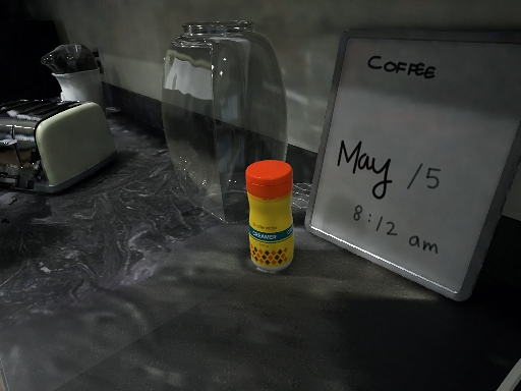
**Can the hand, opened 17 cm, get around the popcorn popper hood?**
yes

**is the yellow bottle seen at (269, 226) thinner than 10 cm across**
yes

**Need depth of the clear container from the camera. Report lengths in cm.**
55.7 cm

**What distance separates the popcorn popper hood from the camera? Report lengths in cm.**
128.4 cm

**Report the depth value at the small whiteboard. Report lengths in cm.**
53.2 cm

